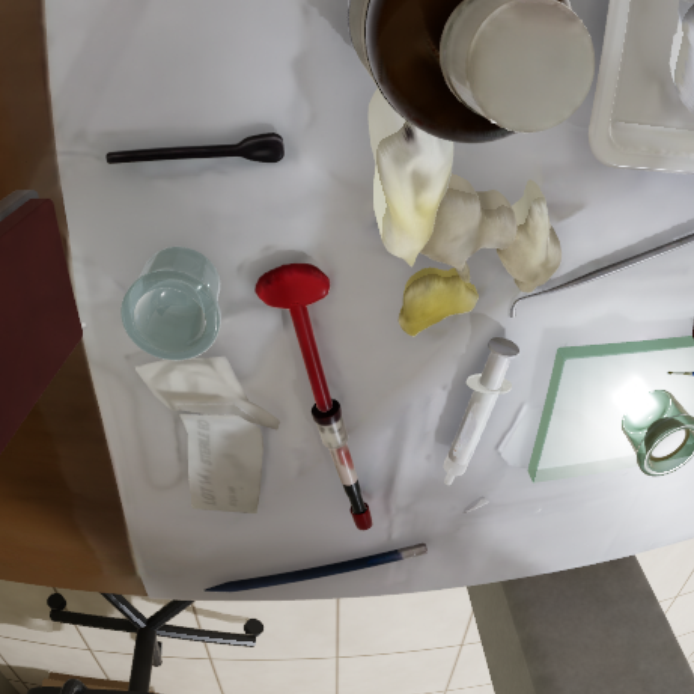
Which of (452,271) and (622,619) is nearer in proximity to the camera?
(452,271)

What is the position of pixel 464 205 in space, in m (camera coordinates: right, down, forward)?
(0.042, -0.049, 0.212)

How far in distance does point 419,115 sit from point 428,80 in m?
0.011

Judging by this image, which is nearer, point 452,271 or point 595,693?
point 452,271

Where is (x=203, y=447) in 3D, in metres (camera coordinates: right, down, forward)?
(-0.066, 0.049, 0.287)

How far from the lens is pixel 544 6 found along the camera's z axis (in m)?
0.096

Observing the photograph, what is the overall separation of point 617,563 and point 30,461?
1.683 feet

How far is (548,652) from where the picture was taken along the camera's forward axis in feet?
1.567

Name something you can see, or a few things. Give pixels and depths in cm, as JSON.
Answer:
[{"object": "small translucent container", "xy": [179, 309], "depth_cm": 23.3}]

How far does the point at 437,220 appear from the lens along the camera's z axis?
21.3 centimetres

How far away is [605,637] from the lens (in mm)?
483

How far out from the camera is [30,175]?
0.210 meters

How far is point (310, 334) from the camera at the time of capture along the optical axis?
0.249m

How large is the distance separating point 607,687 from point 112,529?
404mm

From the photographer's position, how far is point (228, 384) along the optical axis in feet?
0.874

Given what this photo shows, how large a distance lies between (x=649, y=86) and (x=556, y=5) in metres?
0.141

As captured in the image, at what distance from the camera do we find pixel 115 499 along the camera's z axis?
1.026 feet

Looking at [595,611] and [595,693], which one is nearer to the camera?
[595,693]
